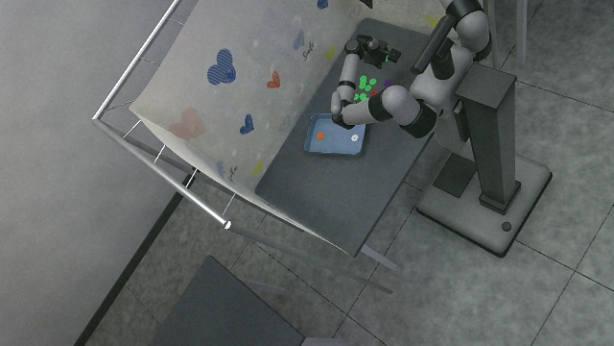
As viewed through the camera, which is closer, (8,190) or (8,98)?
(8,98)

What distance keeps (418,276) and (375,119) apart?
1274 mm

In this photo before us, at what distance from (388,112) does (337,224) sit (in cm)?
66.6

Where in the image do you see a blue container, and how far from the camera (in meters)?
(336, 144), 1.882 meters

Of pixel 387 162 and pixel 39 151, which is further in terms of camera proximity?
pixel 39 151

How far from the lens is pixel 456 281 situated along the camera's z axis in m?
2.187

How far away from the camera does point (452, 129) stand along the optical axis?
1394 millimetres

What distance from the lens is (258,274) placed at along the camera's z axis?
2.670 m

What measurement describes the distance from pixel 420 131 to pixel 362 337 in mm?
1442

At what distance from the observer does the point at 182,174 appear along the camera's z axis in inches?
120.30

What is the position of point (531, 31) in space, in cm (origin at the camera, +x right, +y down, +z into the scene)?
(128.7, -81.0, 246.6)

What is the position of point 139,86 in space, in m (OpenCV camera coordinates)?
(-0.973, -0.505, 2.505)

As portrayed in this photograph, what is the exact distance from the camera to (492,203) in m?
1.970

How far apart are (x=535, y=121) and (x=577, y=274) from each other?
0.799m

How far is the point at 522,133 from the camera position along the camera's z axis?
7.538 feet

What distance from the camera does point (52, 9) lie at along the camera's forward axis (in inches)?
78.85

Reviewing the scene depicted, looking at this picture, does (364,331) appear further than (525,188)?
Yes

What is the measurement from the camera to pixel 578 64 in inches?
90.44
